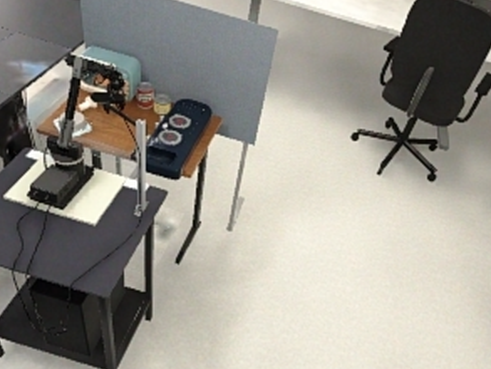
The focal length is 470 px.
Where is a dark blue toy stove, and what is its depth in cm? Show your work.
Location: (175, 135)
Edge pixels: (156, 126), (195, 149)
Span in pixels = √((195 − 156)² + (149 − 126)²) = 45 px
Actual span ≈ 17.8 cm
Depth = focal length × actual span ÷ span in pixels = 470 × 17.8 ÷ 45 = 185.9 cm
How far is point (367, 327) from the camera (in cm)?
221.6
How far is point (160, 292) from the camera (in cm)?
213.0
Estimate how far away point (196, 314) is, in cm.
208.9
